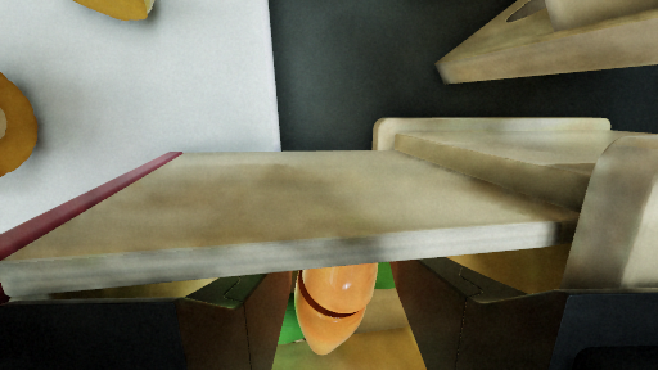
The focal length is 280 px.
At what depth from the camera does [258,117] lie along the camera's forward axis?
0.123 m

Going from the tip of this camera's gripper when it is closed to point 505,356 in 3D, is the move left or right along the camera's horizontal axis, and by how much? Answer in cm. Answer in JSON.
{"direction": "right", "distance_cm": 2.7}

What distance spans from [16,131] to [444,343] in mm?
151

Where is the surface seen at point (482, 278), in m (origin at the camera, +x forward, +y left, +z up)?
(0.070, -0.038, -0.023)

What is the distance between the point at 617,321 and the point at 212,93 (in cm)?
13.1

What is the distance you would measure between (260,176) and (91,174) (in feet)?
0.270

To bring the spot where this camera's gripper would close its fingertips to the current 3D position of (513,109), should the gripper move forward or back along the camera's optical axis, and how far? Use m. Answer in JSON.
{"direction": "forward", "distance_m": 0.048}

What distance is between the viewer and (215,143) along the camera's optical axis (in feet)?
0.400

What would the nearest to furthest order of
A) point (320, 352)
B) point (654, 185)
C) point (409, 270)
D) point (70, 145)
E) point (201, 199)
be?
point (654, 185) < point (201, 199) < point (409, 270) < point (70, 145) < point (320, 352)

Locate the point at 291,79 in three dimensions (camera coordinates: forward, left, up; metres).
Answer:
(0.129, 0.017, 0.049)

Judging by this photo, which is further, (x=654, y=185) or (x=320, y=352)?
(x=320, y=352)

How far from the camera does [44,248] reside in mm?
41

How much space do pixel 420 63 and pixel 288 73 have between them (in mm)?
67

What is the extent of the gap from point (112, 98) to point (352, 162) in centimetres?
9.6

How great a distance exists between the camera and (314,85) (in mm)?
133

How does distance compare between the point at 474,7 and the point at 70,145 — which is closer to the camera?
the point at 70,145

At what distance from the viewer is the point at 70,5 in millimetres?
99

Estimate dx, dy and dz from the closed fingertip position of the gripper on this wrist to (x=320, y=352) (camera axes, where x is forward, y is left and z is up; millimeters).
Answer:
(18, 9, -53)

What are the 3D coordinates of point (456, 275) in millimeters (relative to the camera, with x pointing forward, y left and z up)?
(72, -33, -23)

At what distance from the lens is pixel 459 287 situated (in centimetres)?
6.5

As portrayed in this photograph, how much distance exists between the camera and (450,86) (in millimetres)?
149

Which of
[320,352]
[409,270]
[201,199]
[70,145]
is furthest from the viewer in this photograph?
[320,352]

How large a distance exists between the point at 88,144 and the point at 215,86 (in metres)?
0.055

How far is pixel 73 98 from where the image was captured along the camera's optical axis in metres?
0.106

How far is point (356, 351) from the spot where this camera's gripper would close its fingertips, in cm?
7.6

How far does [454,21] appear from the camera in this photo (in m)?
0.140

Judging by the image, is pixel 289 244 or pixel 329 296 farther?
pixel 329 296
